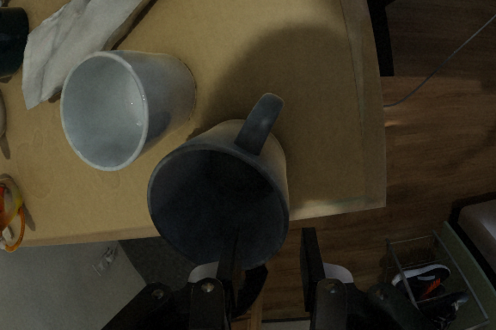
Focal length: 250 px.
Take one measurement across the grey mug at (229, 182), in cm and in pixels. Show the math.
Physical span ≈ 8.3 cm
Opposite edges: (147, 187), (287, 180)
Span in pixels = √((287 - 147)² + (187 - 180)²) = 140 px
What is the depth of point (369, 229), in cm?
117.4
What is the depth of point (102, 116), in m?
0.155
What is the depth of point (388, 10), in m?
0.680
